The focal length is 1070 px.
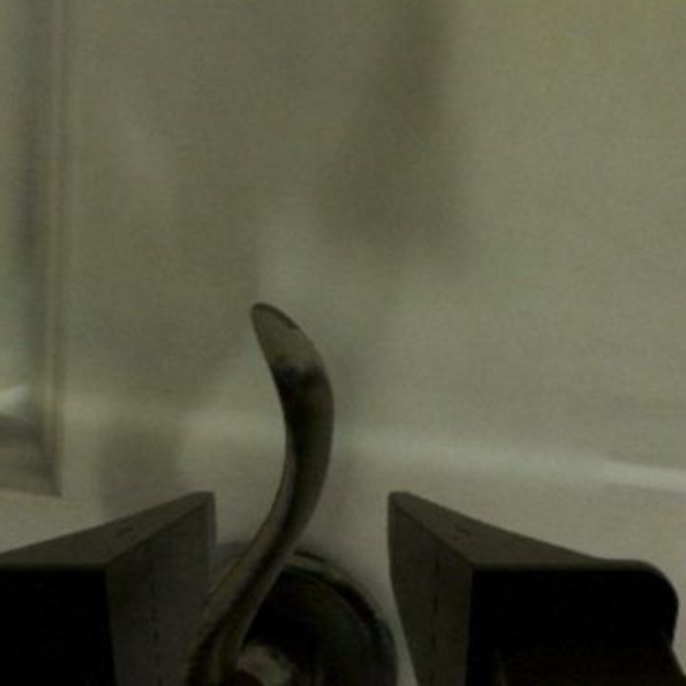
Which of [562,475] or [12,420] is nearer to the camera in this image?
[562,475]

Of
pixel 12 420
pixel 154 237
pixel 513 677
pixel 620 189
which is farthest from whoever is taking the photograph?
pixel 12 420

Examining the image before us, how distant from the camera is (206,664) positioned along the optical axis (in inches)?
9.60

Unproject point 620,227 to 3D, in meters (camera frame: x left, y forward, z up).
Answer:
(-0.068, 0.266, 0.028)

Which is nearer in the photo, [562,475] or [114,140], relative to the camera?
[562,475]

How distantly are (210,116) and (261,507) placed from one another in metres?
0.11

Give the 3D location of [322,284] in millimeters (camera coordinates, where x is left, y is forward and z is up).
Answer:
(6, 285, 15)

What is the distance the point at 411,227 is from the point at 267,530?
0.295 ft

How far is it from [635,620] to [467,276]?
140 mm

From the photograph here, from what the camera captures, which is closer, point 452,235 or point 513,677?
point 513,677

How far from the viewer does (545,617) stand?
0.483ft

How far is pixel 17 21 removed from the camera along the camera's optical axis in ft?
1.02

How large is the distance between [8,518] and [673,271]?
19.7cm

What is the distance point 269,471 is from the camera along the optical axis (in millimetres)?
291

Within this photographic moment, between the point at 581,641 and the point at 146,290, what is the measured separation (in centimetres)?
18.4

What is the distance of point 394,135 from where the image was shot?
10.93 inches

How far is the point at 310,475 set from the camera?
0.771ft

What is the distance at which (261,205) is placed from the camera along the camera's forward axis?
0.942ft

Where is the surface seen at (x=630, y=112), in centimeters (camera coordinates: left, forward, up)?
(-6.9, 26.4, 5.5)

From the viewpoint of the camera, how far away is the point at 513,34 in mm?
269

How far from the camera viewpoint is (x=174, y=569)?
0.18 metres

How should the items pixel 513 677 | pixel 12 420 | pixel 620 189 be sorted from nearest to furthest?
pixel 513 677
pixel 620 189
pixel 12 420

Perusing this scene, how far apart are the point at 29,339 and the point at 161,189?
0.06 metres
